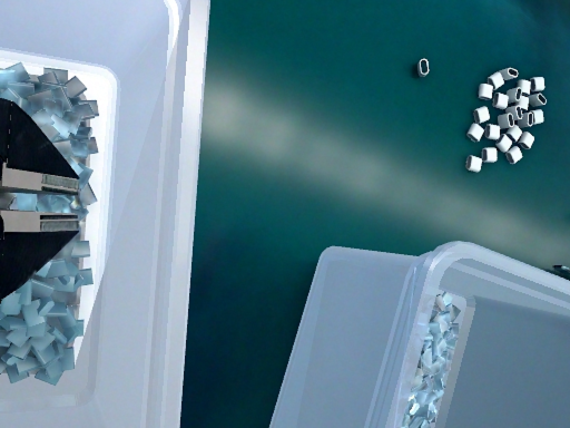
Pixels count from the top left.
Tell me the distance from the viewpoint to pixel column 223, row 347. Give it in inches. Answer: 11.3 inches.
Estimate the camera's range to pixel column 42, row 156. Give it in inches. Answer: 5.4 inches.
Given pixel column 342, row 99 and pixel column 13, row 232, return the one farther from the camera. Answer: Pixel column 342, row 99.
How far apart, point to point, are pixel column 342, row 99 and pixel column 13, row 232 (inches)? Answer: 9.1 inches.
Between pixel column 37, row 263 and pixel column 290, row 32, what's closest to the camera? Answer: Pixel column 37, row 263.
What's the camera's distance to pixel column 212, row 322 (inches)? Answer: 11.2 inches.
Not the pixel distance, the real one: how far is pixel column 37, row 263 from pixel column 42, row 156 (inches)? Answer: 1.2 inches.
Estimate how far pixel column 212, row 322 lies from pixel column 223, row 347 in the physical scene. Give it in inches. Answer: 0.7 inches.
